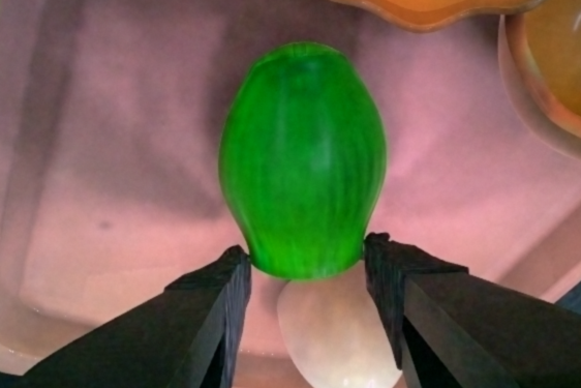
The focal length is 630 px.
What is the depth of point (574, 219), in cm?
16.5
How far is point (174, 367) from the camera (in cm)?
8.3
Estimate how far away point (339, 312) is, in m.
0.161
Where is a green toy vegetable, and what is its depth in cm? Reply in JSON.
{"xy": [297, 177], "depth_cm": 11.7}
